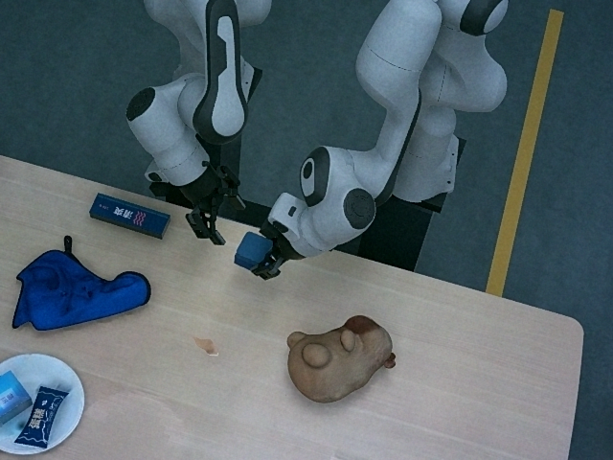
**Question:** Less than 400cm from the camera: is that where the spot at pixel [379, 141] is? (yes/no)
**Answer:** yes

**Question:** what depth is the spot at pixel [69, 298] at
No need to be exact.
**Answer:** 227cm

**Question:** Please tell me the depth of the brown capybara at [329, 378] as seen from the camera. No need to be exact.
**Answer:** 214cm

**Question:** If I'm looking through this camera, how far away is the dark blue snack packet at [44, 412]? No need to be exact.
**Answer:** 213cm

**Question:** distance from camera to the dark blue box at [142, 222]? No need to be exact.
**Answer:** 238cm

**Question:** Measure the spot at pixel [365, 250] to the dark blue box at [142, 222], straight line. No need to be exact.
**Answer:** 58cm

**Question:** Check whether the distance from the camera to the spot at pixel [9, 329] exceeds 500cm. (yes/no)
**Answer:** no

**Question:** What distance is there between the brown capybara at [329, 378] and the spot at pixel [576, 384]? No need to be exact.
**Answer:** 52cm

